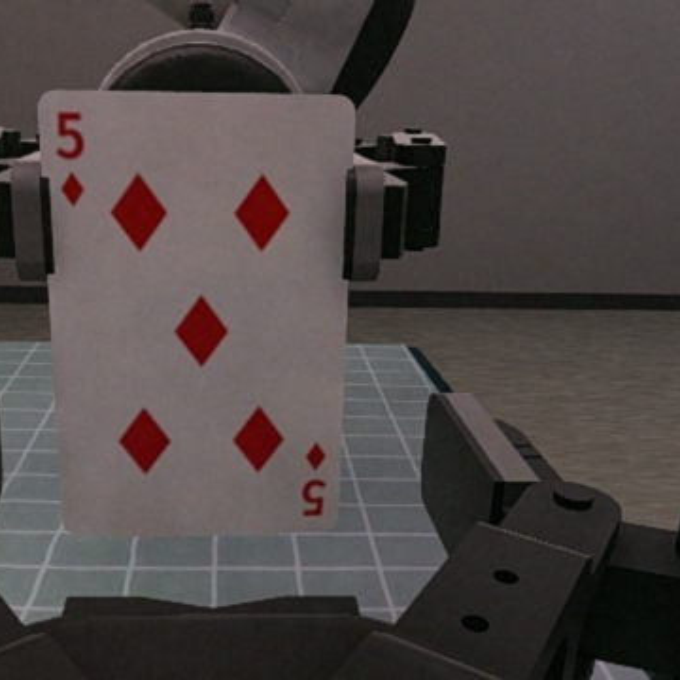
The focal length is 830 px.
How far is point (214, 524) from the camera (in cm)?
16.7
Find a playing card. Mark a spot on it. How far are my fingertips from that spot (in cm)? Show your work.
Where the fingertips would meet: pixel (215, 433), depth ≈ 15.5 cm
Playing card: pixel (206, 350), depth ≈ 15.6 cm
Forward = object depth - fingertip depth = 15.6 - 15.5 = 0.1 cm
Right of the fingertips ≈ -0.2 cm
Down from the fingertips ≈ -1.5 cm
Straight-line distance = √(forward² + right² + down²) = √(0.1² + (-0.2)² + (-1.5)²) = 1.5 cm
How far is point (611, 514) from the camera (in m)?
0.105
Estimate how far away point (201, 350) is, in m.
0.156
